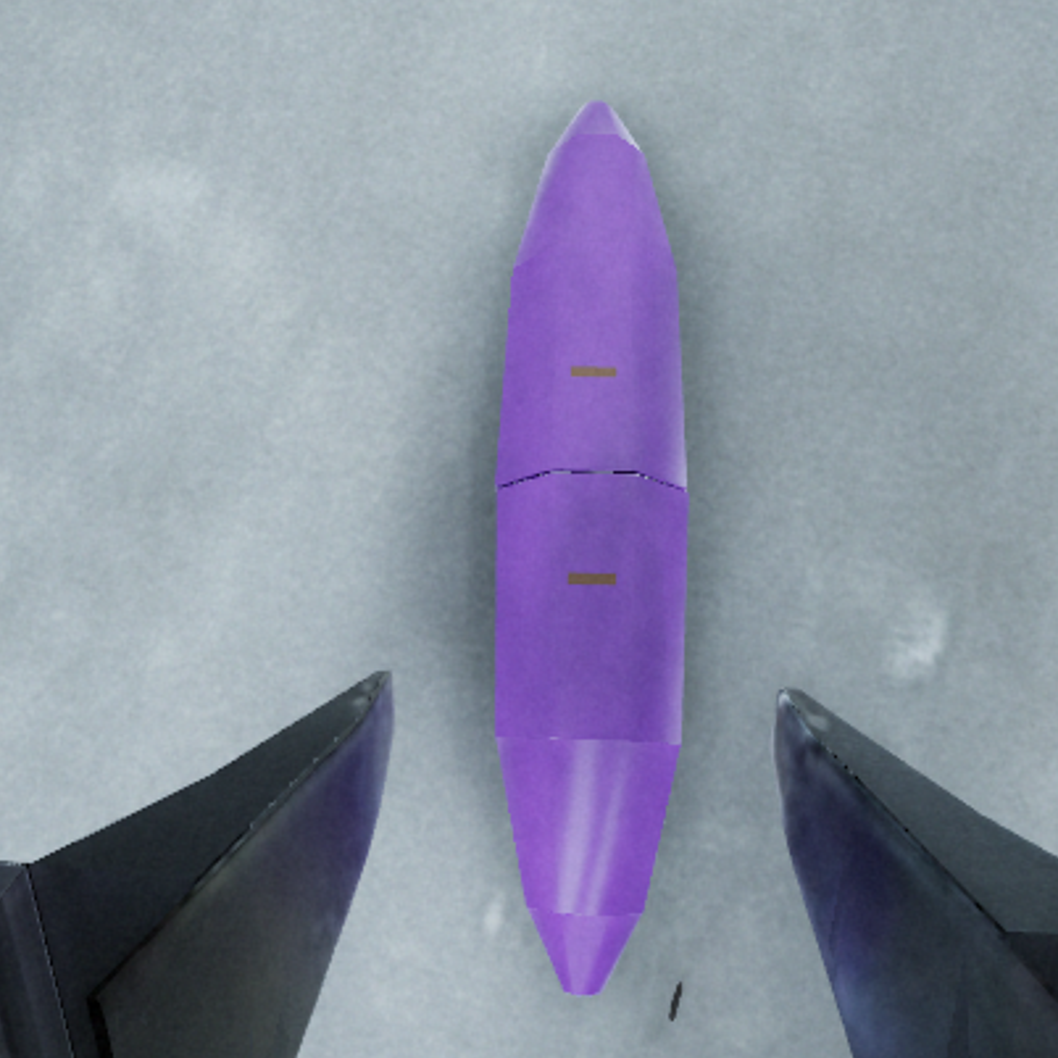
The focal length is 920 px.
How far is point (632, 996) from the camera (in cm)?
16.9
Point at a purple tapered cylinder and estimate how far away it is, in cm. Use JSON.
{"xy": [572, 543], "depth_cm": 15.2}
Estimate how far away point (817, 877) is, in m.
0.108
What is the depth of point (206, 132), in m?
0.213
